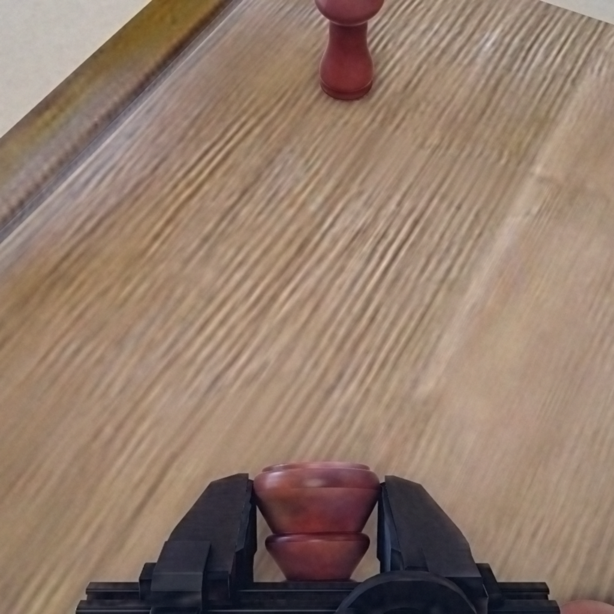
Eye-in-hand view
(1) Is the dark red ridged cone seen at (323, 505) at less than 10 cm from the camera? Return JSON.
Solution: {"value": false}
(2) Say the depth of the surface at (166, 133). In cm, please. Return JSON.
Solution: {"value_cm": 31.0}
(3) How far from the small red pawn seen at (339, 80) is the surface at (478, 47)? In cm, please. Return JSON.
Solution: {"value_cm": 7.7}
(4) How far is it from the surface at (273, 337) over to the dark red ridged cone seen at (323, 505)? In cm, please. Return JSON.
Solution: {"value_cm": 9.5}
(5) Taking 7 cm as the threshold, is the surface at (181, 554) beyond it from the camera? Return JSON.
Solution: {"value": true}
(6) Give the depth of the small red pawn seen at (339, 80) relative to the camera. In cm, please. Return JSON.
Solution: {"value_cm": 30.8}
